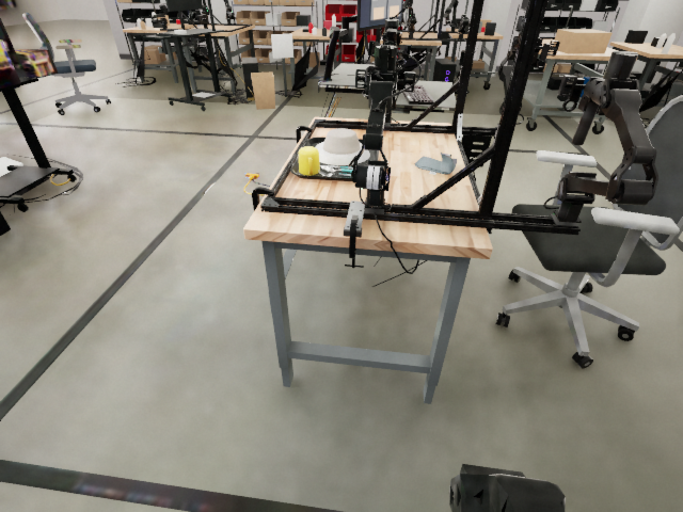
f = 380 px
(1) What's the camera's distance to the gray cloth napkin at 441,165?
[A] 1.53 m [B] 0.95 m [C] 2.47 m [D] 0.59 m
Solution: A
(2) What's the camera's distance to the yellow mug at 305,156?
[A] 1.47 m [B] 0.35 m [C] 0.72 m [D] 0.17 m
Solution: A
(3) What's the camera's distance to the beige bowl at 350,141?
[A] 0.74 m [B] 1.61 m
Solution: B
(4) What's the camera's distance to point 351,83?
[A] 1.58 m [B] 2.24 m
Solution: B
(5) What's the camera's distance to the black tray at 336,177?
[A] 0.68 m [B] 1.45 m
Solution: B
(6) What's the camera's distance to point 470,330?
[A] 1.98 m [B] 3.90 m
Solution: A
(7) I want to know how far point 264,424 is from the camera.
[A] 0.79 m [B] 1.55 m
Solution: B
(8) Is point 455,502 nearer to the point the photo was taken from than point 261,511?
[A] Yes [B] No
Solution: A
